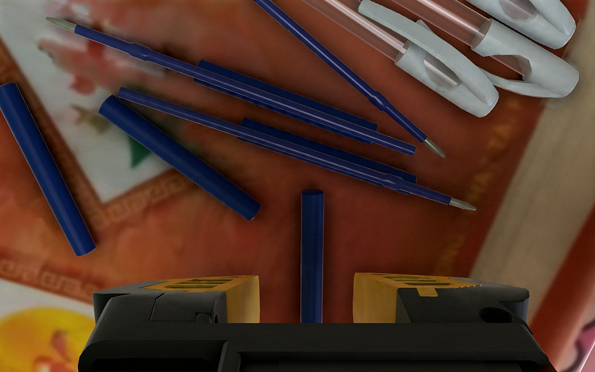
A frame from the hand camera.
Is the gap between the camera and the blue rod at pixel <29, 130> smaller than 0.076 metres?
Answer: no
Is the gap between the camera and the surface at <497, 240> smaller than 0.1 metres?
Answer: no
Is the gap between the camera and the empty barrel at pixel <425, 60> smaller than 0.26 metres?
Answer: yes
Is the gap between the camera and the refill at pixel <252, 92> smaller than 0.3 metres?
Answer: yes
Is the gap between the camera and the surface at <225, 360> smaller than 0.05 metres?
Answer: no
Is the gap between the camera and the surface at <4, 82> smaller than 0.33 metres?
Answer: yes
